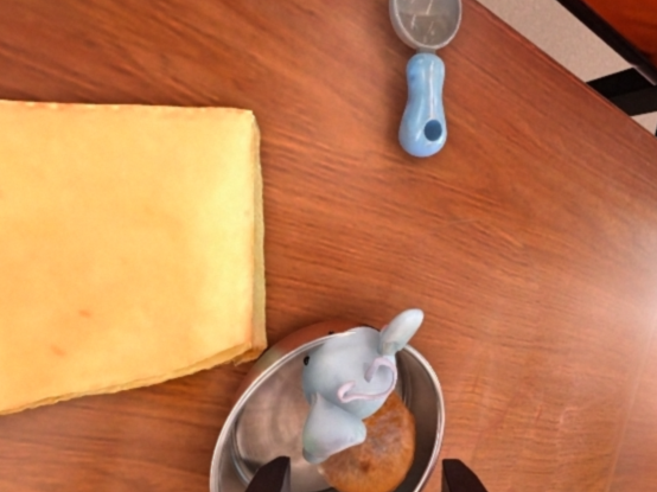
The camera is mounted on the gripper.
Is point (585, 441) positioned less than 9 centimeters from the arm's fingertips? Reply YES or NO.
NO
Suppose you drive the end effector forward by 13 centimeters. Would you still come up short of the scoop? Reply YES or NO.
NO
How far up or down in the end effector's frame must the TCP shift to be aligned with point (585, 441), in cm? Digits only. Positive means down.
7.2
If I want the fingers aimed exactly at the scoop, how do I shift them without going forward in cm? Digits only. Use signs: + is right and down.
[2.9, -18.9]
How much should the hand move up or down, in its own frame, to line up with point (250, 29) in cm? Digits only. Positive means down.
-17.6
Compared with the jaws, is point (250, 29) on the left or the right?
left
